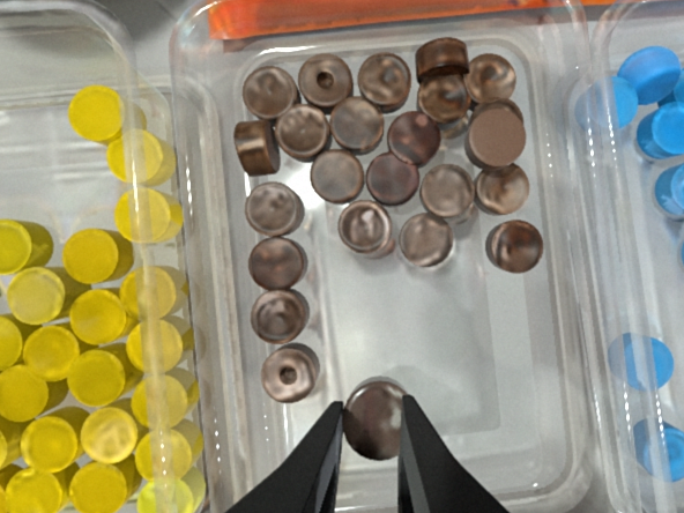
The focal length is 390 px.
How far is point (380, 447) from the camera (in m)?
0.10
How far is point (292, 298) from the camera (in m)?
0.13
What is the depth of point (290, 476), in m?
0.07
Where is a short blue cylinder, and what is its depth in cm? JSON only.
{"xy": [646, 79], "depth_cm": 13.3}
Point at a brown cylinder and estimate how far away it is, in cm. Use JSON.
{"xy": [369, 421], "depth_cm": 10.0}
